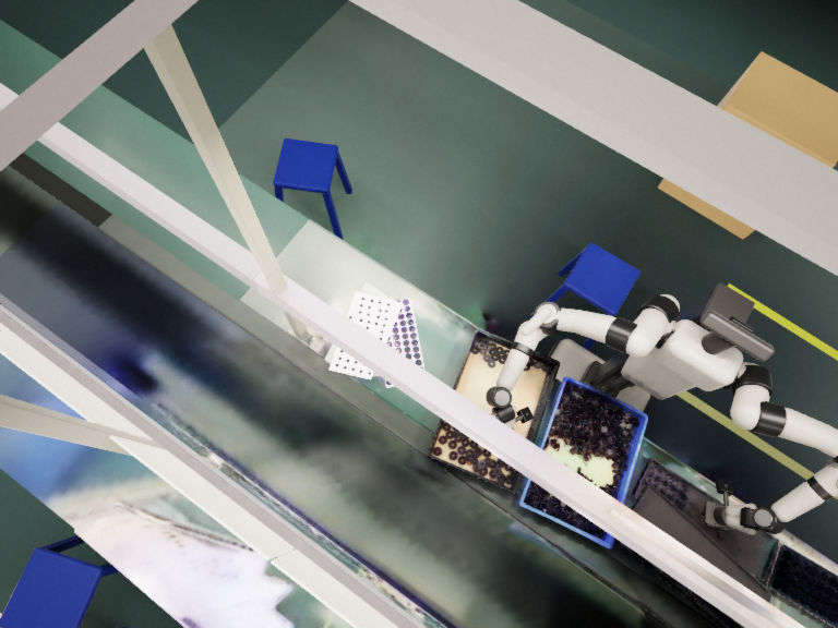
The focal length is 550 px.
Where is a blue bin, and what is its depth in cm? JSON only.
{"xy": [598, 472], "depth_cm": 181.9}
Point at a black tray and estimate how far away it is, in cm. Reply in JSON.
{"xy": [792, 554], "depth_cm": 175.0}
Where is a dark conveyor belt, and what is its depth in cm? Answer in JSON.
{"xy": [81, 296], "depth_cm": 193.6}
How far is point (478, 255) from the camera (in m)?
2.899
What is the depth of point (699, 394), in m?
2.706
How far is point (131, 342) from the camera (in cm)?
188.9
